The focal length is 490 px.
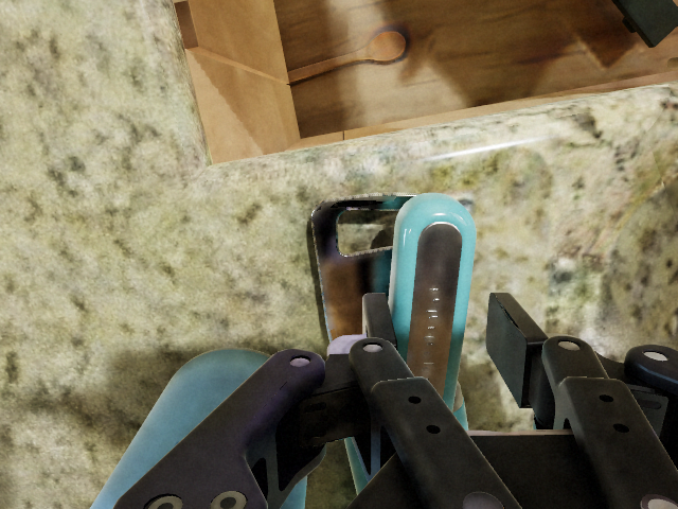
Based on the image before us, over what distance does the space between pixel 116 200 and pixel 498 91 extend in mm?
947

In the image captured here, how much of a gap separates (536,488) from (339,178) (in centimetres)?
13.4

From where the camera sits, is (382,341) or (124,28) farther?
(124,28)

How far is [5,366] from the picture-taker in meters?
0.216

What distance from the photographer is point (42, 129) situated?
18.6 cm

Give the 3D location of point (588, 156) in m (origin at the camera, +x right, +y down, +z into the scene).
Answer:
(0.096, -0.038, 0.188)

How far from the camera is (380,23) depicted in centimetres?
95.4

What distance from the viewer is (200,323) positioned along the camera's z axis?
0.209 metres

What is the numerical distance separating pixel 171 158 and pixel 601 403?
6.50 inches

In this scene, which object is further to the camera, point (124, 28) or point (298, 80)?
point (298, 80)

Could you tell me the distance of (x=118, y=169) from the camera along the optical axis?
0.191 m

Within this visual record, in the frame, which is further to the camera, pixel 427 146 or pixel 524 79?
pixel 524 79

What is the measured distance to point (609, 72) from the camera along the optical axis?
97.7 centimetres

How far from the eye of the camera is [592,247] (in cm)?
19.8

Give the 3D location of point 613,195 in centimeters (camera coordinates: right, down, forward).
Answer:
(10.8, -2.3, 19.2)

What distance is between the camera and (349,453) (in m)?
0.206

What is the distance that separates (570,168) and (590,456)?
0.135 metres
